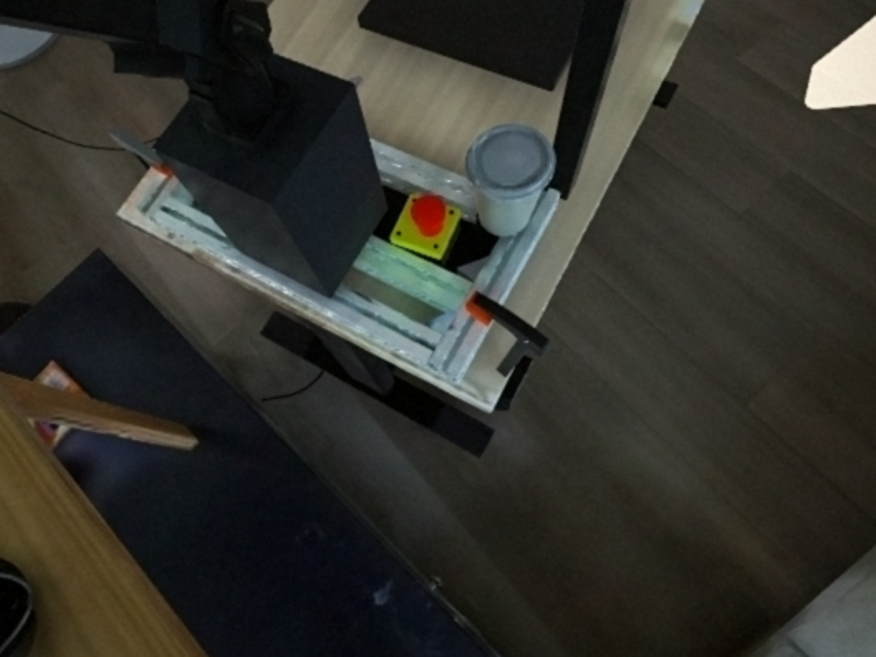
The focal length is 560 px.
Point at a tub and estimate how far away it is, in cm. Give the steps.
Pixel: (510, 176)
Edge pixels: (480, 218), (529, 127)
Apparent size = √((529 − 480)² + (218 − 127)²) = 103 px
Real size ≈ 11.5 cm
Distance = focal length × real size / apparent size = 560 × 11.5 / 103 = 62.5 cm
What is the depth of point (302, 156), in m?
0.496
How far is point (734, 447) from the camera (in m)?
1.227
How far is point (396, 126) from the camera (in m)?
0.802
